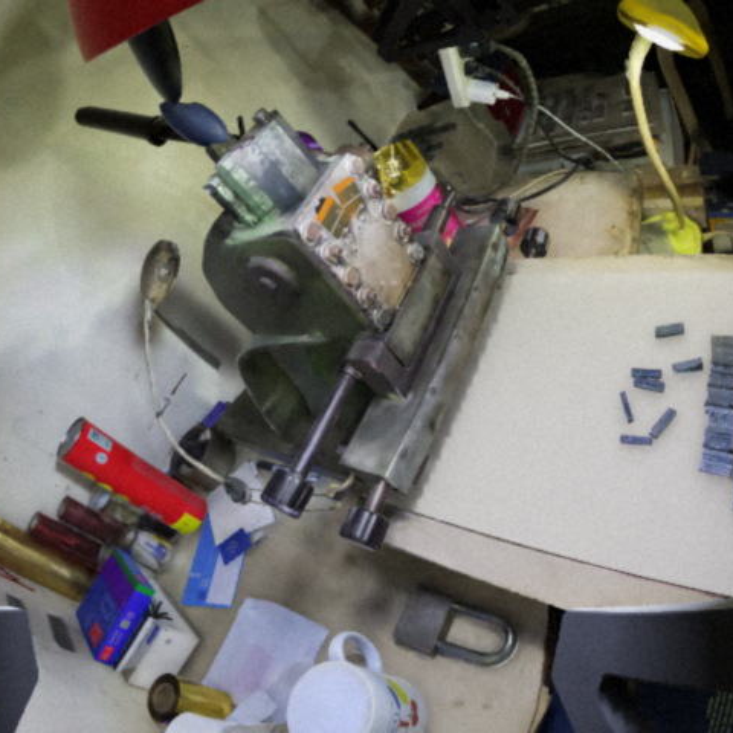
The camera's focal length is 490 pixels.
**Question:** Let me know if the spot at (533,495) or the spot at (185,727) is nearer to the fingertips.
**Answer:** closer: the spot at (533,495)

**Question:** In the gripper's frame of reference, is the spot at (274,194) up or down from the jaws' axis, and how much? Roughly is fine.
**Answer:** A correction of 17 centimeters up.

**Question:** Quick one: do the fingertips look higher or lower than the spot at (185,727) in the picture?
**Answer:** In the picture, the fingertips appear higher than the spot at (185,727).

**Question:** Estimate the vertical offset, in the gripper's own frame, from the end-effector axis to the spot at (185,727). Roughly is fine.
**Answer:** It's 29 centimeters down.

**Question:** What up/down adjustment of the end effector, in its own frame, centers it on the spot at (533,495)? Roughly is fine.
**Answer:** Move 3 centimeters down.

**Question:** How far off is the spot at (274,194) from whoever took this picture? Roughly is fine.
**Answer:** About 29 centimeters from the camera.

